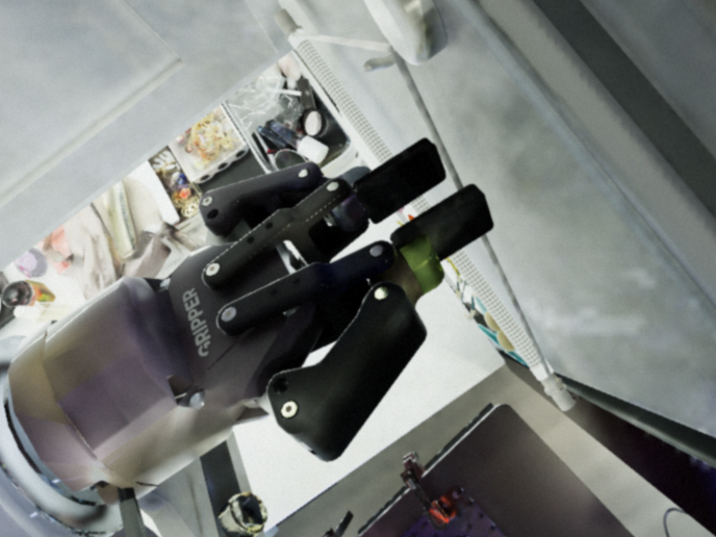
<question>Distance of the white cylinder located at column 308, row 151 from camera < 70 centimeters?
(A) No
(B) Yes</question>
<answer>A</answer>
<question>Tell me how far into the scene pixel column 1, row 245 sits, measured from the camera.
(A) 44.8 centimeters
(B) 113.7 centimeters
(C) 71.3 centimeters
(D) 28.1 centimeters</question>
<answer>A</answer>
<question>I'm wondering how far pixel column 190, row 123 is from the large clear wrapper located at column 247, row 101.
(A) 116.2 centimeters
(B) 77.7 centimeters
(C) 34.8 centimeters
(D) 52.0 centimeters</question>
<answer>D</answer>
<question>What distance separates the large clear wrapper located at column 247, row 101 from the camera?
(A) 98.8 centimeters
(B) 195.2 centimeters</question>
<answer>A</answer>
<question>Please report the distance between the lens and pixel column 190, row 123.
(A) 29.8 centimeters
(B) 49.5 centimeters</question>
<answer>B</answer>
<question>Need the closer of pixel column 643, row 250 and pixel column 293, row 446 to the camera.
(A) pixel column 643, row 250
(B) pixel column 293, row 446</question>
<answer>A</answer>
